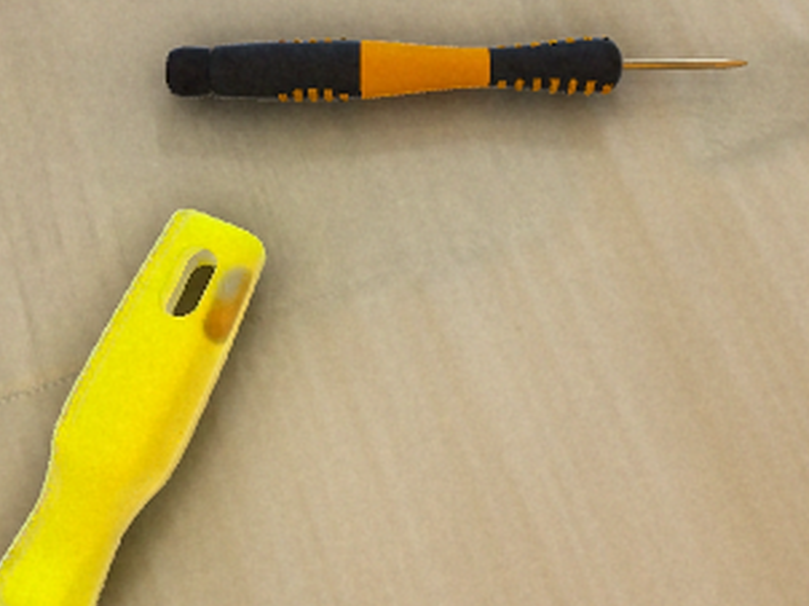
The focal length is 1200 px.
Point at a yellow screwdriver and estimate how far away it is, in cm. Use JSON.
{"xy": [92, 481], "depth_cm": 23.5}
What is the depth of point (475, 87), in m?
0.274
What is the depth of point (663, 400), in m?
0.252
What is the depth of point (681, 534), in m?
0.243
